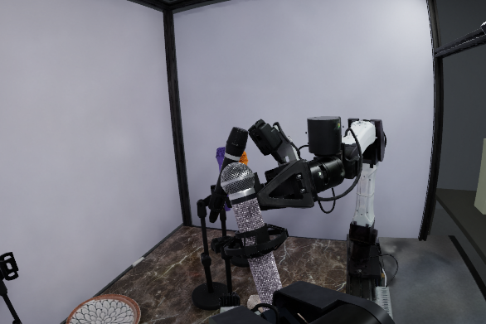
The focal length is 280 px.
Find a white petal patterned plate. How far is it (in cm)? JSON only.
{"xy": [117, 315], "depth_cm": 69.2}
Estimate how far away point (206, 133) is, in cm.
115.8
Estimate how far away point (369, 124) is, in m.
0.621
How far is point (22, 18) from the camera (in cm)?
48.4
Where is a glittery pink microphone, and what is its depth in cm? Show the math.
Pixel: (244, 205)
Endpoints: (230, 163), (257, 228)
Span in pixels = sqrt((257 - 230)^2 + (228 - 163)^2) = 70 px
Actual span ≈ 10.0 cm
Depth = focal length * actual span / span in pixels = 280 * 10.0 / 70 = 40.0 cm
